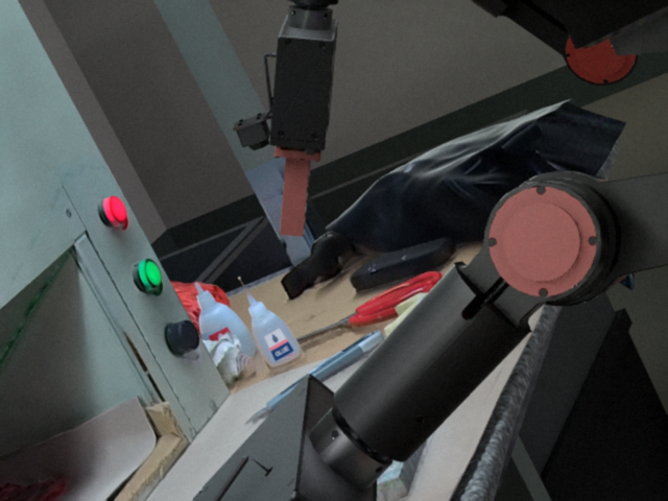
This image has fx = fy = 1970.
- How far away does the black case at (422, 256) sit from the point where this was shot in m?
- The depth is 1.90 m.
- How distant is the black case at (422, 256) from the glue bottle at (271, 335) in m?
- Just about 0.18 m.
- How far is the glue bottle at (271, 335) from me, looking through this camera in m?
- It's about 1.81 m away.
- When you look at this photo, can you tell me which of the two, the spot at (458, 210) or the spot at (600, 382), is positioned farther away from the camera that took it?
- The spot at (600, 382) is deeper.
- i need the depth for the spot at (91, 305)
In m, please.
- Approximately 1.71 m.
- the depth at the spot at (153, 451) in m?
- It's about 1.70 m away.
